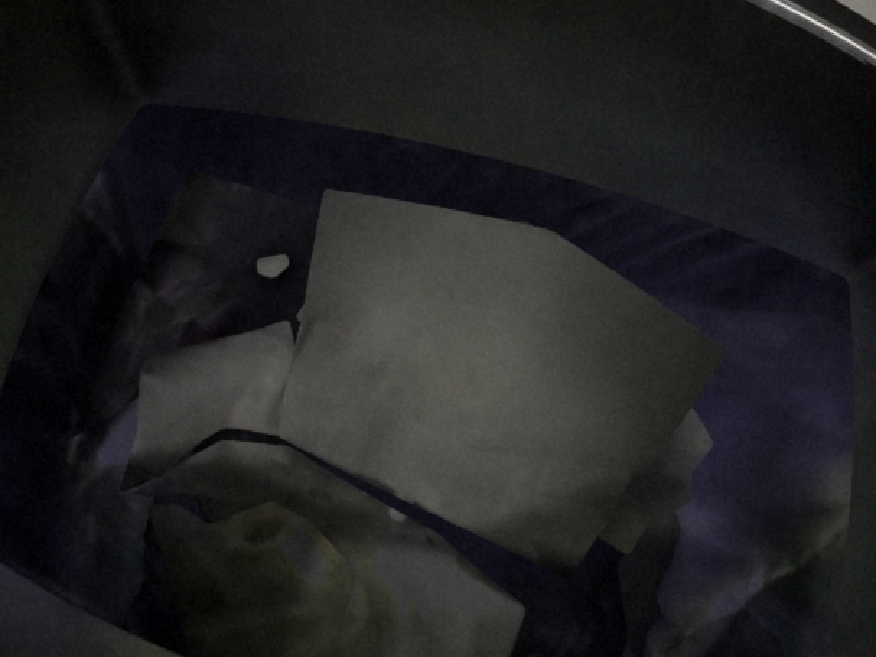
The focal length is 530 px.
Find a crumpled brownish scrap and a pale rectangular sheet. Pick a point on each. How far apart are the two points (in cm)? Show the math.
Crumpled brownish scrap: pixel (266, 573), depth: about 20.9 cm
Pale rectangular sheet: pixel (505, 324), depth: about 22.5 cm
Difference across the image: about 15.4 cm
Depth difference = 22.5 - 20.9 = 1.6 cm
Distance = sqrt(difference across the image^2 + depth difference^2) = sqrt(15.4^2 + 1.6^2) = 15.5 cm
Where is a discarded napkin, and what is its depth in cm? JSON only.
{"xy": [209, 390], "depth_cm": 20.3}
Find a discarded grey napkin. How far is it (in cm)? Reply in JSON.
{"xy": [456, 630], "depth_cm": 20.3}
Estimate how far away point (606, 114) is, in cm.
12.1
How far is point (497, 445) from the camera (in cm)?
21.0
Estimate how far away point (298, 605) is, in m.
0.207
